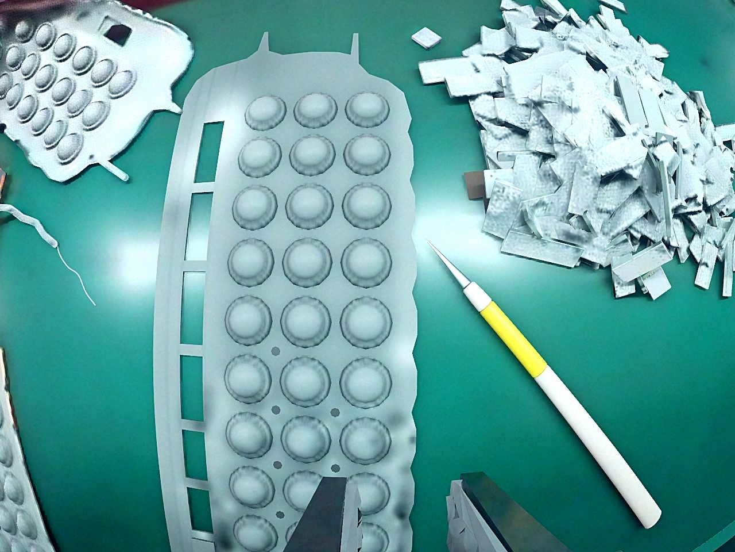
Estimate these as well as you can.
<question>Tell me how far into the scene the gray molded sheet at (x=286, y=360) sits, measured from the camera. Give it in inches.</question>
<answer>5.5</answer>
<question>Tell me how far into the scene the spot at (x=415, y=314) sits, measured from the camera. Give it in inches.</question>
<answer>5.6</answer>
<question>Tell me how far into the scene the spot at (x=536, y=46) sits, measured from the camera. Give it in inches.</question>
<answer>6.0</answer>
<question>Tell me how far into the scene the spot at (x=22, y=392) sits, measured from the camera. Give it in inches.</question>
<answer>5.4</answer>
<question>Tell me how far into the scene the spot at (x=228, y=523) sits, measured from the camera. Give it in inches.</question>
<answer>5.1</answer>
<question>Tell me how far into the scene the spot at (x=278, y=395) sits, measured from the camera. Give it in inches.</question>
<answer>5.4</answer>
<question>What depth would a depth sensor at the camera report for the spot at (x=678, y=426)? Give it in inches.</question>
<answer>5.4</answer>
